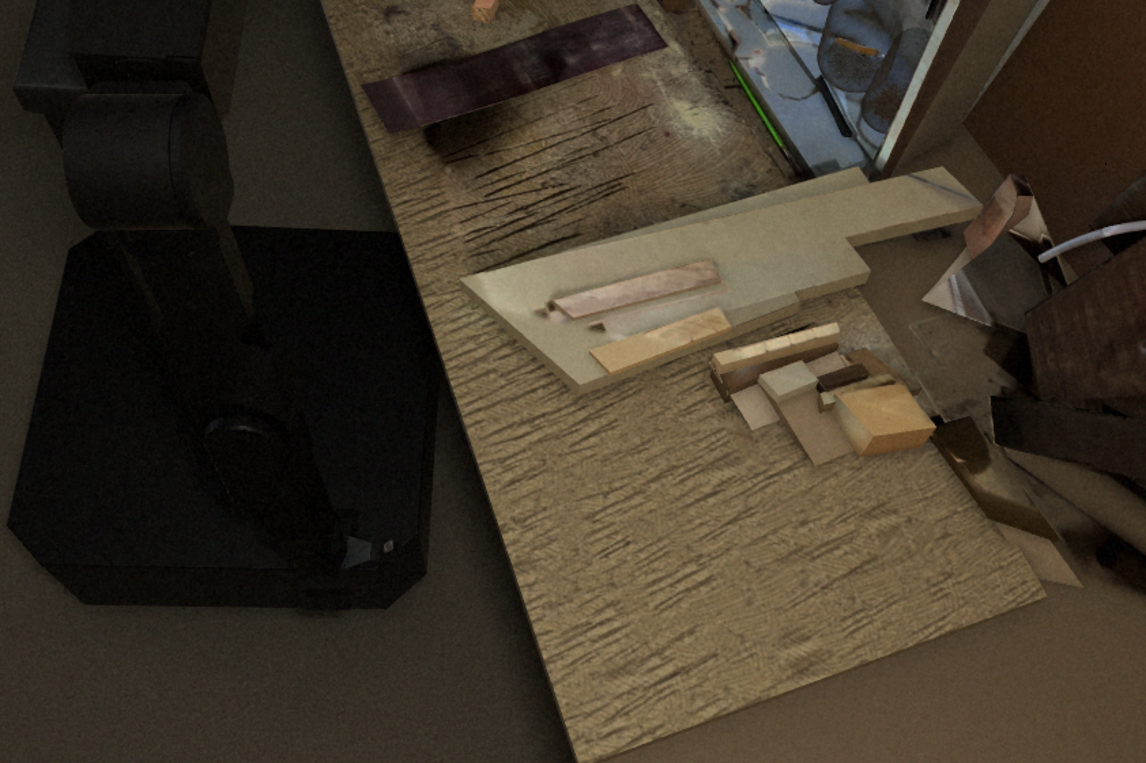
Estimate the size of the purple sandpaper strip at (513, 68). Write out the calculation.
Real size ≈ 40.1 cm
Edge pixels: (375, 110), (654, 27)
Apparent size = sqrt((654 - 375)^2 + (110 - 27)^2) = 291 px
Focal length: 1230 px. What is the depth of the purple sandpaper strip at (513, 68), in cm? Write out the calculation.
Depth = focal length * real size / apparent size = 1230 * 40.1 / 291 = 169.5 cm
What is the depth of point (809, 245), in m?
1.498
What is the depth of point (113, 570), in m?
1.829
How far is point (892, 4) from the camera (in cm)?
169.2
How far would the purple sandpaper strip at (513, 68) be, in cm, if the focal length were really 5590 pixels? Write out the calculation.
Depth = focal length * real size / apparent size = 5590 * 40.1 / 291 = 770.3 cm
